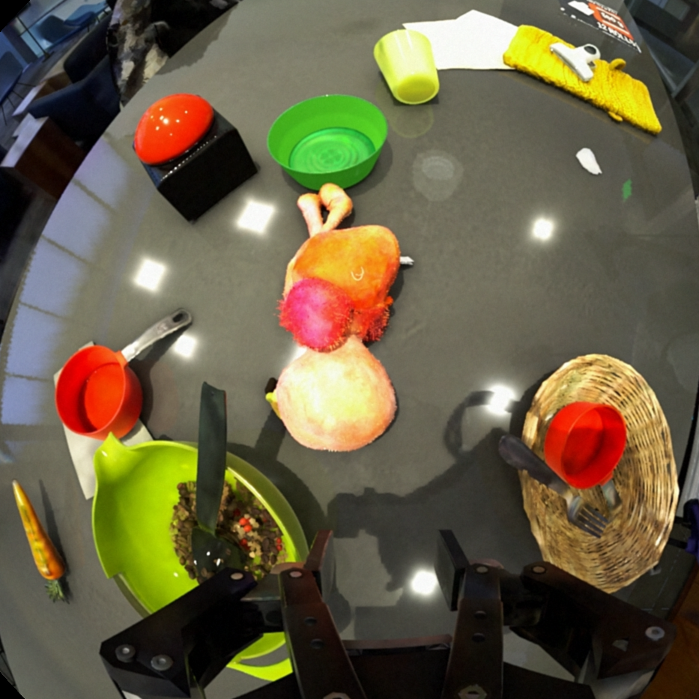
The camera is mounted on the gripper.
Operator: Where is the wicker basket near column 567, row 374 relative to my fingertips, in my own frame? No need to be exact.
Robot: 15 centimeters to the right / 8 centimeters up / 9 centimeters forward.
Operator: Where along the depth axis is the dark spoon near column 209, row 470, counting from the camera? No need to be exact.
Robot: 19 centimeters.
Operator: how far left or right do the fingers have to go to be in line with the dark spoon near column 209, row 470
No need to be exact.
Robot: 11 centimeters to the left.
Operator: Forward distance along the gripper's pointing direction, fingertips to the surface at column 212, row 521? No need to be exact.
Robot: 7 centimeters.
Operator: Please state the horizontal and vertical adjustment that aligns the gripper's axis with the surface at column 389, row 403. No need to be exact.
Robot: 1 centimeter to the right / 6 centimeters up.
Operator: In gripper-forward terms, how far away is the surface at column 389, row 403 from the tips? No need to be exact.
Robot: 9 centimeters.
Operator: Please report the distance between the fingertips and the surface at column 193, row 482. No need to be exact.
Robot: 21 centimeters.
Operator: Operator question: is the surface at column 212, row 521 on the right of the gripper? True or false?
Robot: False.
